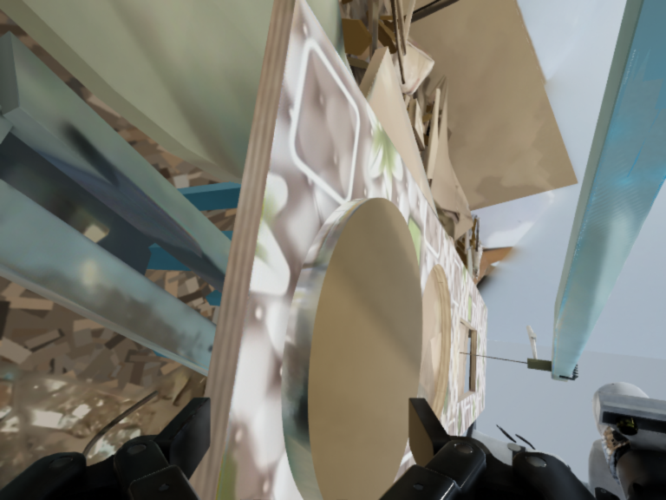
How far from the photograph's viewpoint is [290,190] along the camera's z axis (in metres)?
0.206

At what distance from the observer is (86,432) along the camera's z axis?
1001 millimetres

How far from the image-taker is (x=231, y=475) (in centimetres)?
16.3

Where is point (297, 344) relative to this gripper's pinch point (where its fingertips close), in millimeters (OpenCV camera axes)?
(-10, -20, 34)

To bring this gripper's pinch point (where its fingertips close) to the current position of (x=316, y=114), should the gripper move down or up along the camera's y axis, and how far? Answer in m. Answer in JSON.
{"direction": "up", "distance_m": 0.164}

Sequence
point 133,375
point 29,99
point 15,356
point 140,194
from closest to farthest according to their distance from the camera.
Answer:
point 29,99 < point 140,194 < point 15,356 < point 133,375

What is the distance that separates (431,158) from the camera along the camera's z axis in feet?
4.613

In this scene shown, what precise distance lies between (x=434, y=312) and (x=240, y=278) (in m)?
0.528

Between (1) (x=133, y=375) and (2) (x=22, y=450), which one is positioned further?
(1) (x=133, y=375)

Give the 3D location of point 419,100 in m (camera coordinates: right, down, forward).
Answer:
(0.363, -0.630, 1.459)

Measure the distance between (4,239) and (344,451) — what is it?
0.880ft

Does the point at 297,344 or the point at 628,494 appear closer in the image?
the point at 297,344

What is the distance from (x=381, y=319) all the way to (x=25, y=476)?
229mm

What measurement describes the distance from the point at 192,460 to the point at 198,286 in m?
1.154

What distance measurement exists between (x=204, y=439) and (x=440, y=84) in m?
1.608

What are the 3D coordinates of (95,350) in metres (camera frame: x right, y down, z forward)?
(-0.691, 0.292, 1.010)

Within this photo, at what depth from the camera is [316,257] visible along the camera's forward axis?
0.216 metres

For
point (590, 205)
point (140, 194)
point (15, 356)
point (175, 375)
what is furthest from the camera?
point (175, 375)

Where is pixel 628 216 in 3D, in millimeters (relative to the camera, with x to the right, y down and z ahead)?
(274, -31, 322)

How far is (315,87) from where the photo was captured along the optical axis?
231 mm

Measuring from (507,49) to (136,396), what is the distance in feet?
5.849

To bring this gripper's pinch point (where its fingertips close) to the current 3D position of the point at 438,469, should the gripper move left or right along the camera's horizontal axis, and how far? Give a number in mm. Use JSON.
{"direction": "right", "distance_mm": 38}

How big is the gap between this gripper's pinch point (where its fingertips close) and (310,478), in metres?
0.068

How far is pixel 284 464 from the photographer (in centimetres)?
19.9

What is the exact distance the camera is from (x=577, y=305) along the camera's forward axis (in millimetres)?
475

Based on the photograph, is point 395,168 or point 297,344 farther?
point 395,168

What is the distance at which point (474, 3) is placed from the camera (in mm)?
1211
